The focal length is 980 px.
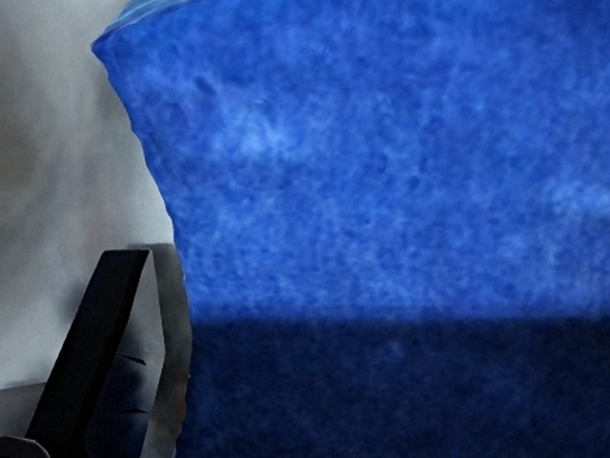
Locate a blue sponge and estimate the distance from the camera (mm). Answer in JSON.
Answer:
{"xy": [357, 253], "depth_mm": 125}

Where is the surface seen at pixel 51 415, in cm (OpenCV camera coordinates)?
(-2.9, 2.2, 11.9)

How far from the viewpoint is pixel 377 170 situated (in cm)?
11.7

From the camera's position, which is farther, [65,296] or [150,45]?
[65,296]

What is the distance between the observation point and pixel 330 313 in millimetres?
131

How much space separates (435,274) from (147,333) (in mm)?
44

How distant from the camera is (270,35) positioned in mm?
107

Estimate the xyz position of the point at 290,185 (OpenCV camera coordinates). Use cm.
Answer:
(-0.2, -0.5, 11.9)

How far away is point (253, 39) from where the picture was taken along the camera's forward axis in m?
0.107

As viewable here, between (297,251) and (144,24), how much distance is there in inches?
1.36

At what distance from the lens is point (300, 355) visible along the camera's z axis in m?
0.135

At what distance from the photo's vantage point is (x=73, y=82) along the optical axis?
131 mm

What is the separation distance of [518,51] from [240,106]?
32 mm

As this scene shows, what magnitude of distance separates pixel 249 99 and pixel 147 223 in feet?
0.154

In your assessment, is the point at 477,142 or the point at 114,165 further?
the point at 114,165

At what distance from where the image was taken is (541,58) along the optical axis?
10.9cm

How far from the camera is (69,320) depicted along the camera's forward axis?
15.5cm
